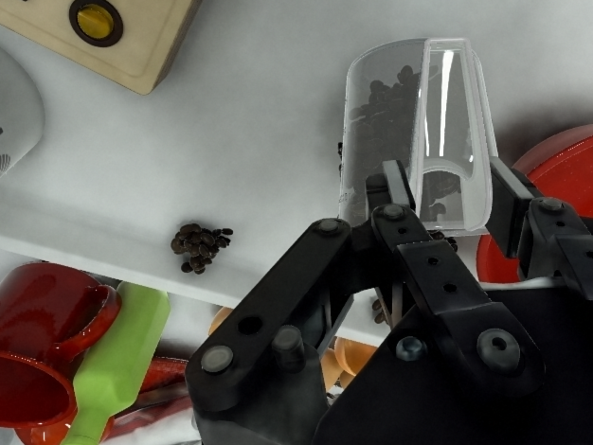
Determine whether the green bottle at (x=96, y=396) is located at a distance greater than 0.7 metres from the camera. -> nope
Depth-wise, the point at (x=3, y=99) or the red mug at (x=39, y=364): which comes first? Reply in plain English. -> Looks like the point at (x=3, y=99).
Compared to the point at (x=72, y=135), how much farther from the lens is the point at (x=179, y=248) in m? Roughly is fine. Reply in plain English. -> Looks like 0.04 metres.
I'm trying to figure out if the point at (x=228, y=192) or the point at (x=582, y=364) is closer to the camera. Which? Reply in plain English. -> The point at (x=582, y=364) is closest.
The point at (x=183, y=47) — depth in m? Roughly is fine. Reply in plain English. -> About 0.25 metres.
